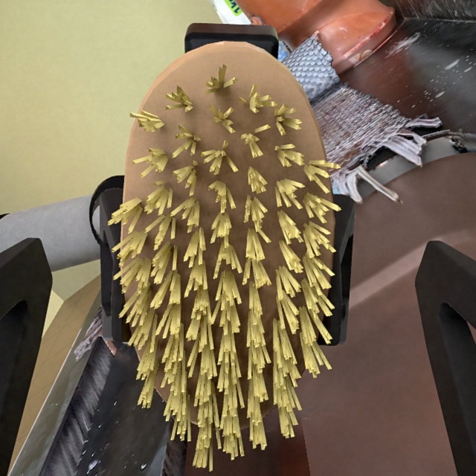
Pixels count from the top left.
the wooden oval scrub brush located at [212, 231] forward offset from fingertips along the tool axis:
2.2 centimeters
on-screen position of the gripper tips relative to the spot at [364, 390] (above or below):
above
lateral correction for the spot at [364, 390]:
right
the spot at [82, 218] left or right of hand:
left
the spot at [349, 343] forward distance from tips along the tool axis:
22.5 centimeters
